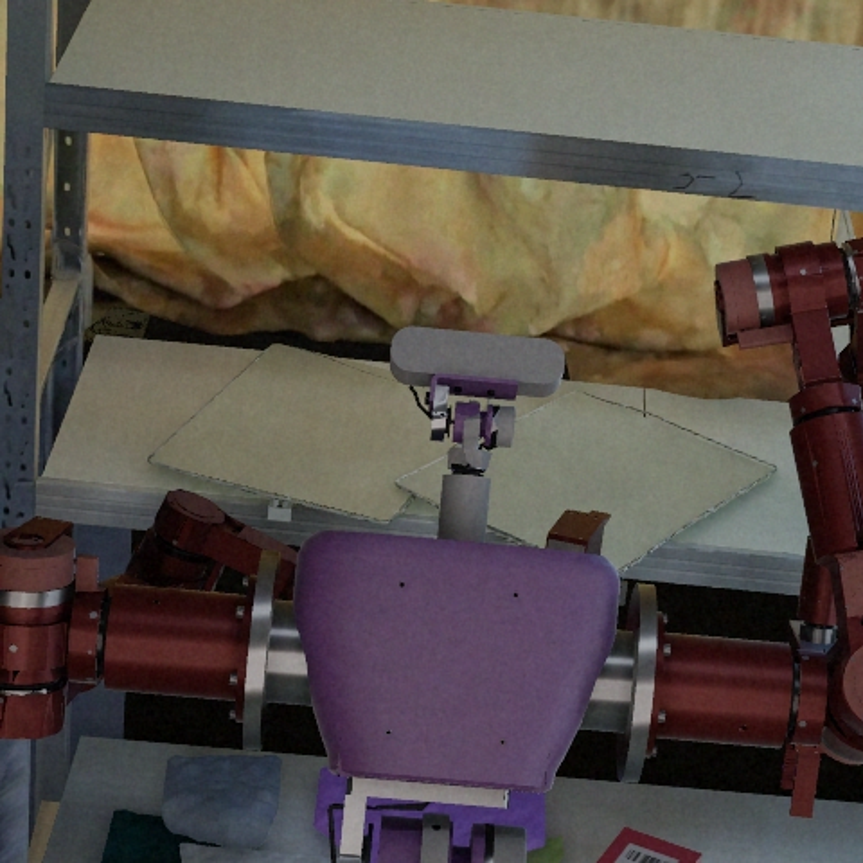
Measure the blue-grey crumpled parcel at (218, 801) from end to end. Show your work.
Real span ~ 14.8 cm
Endpoints: (161, 801), (278, 801)
Span in the image = 278 - 161 = 117 px
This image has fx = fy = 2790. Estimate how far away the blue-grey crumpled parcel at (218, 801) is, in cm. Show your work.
Distance = focal length * real span / span in the image = 2790 * 14.8 / 117 = 352.9 cm
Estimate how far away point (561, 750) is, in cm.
240.4
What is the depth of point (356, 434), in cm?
330.9
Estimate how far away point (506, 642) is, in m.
2.380
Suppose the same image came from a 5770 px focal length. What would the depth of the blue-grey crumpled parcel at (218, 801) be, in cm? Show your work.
Distance = focal length * real span / span in the image = 5770 * 14.8 / 117 = 729.9 cm
